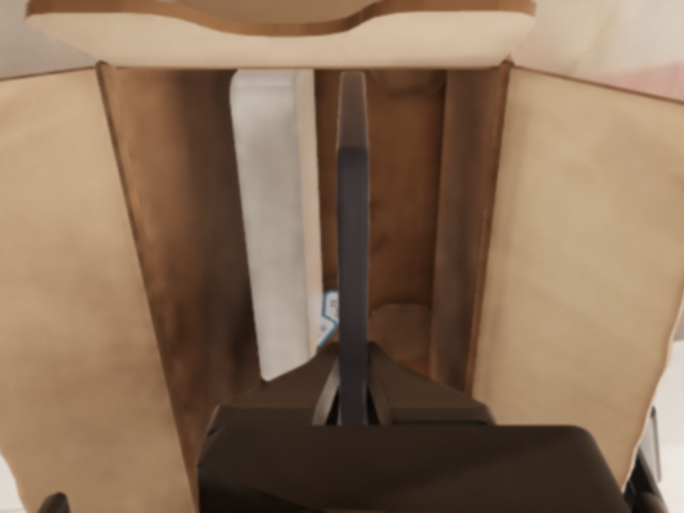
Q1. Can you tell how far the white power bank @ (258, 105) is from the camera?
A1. 22.5 cm

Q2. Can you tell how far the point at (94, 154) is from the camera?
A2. 16.3 cm

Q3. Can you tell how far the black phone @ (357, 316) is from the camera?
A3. 16.5 cm

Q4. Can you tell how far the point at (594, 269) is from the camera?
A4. 15.2 cm

